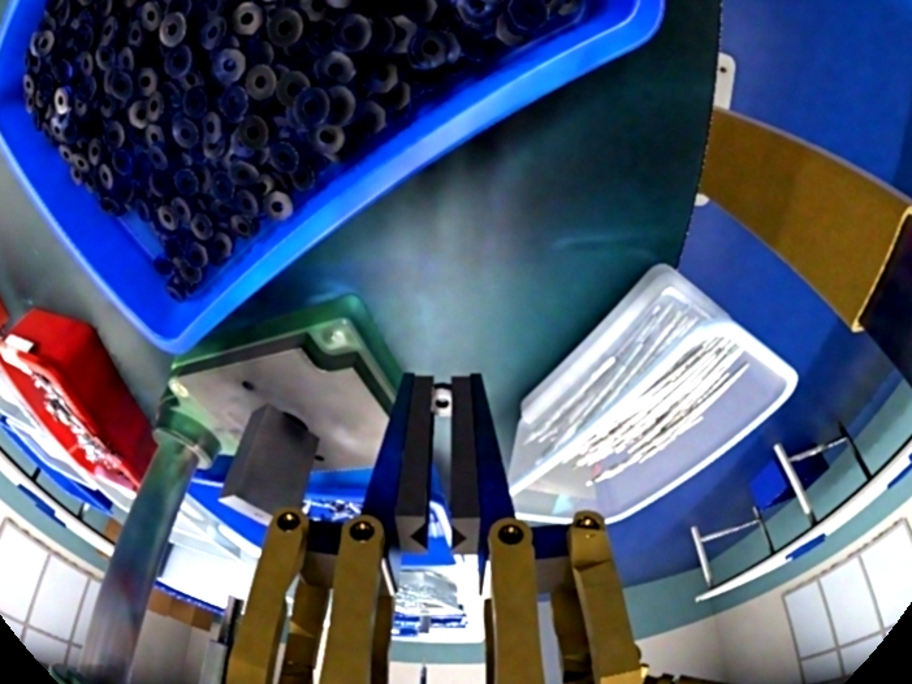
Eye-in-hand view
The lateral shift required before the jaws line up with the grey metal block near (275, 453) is 4.0 in to the left.
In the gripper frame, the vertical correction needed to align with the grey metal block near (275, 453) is 2.6 in down.
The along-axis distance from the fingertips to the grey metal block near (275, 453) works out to 1.0 in.
